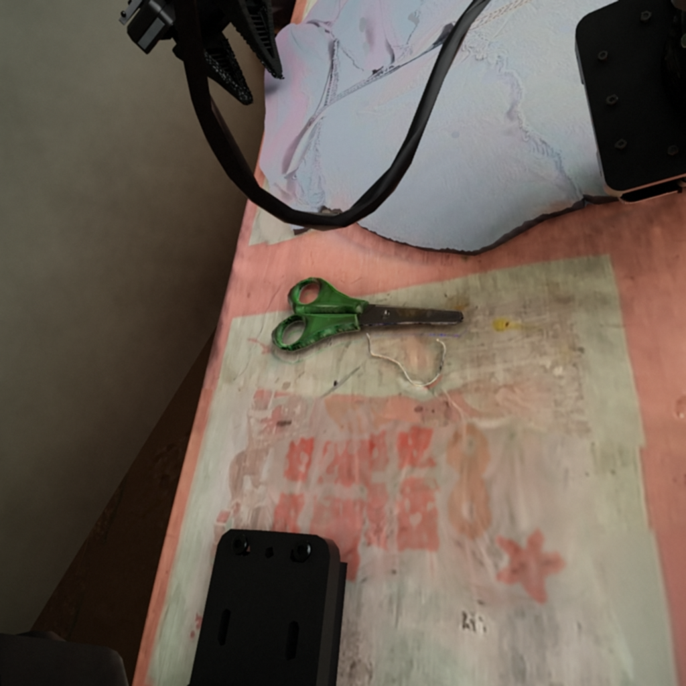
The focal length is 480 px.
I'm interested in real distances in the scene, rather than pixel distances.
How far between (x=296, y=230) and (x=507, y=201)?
0.522 feet

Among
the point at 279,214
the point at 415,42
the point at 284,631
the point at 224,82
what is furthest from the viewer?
the point at 224,82

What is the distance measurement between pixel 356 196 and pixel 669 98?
21.3 cm

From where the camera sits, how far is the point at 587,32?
175 mm

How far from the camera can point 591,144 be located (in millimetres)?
273

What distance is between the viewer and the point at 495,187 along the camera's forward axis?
0.294 meters

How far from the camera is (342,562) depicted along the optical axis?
241mm

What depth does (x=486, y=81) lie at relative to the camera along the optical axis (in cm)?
33.7

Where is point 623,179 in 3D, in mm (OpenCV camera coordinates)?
(101, -59, 175)

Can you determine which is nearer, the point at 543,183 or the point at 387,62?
the point at 543,183

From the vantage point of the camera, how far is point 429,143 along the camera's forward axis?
338 mm

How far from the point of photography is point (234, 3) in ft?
1.360

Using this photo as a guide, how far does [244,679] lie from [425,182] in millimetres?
298

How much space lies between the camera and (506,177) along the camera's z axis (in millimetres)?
293

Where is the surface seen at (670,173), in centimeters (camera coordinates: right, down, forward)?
(11.4, -5.9, 16.9)

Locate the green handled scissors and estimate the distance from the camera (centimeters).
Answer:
(351,314), 30.4 centimeters

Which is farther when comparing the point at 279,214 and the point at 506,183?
the point at 506,183

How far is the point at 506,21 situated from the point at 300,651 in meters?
0.418
